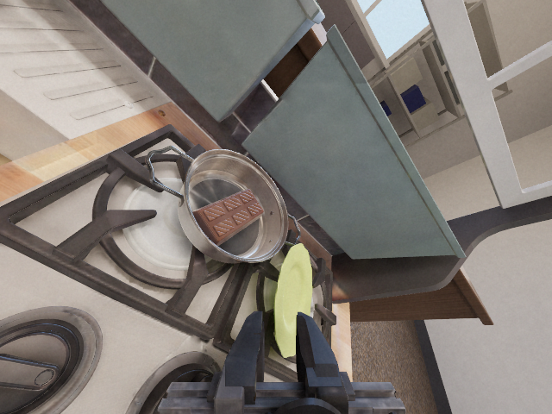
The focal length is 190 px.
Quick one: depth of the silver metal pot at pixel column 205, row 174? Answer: From the viewpoint of this photo, the silver metal pot at pixel column 205, row 174 is 16.9 cm away.
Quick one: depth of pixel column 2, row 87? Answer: From the viewpoint of this photo, pixel column 2, row 87 is 12.2 cm away.
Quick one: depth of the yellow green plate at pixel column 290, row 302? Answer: From the viewpoint of this photo, the yellow green plate at pixel column 290, row 302 is 17.2 cm away.
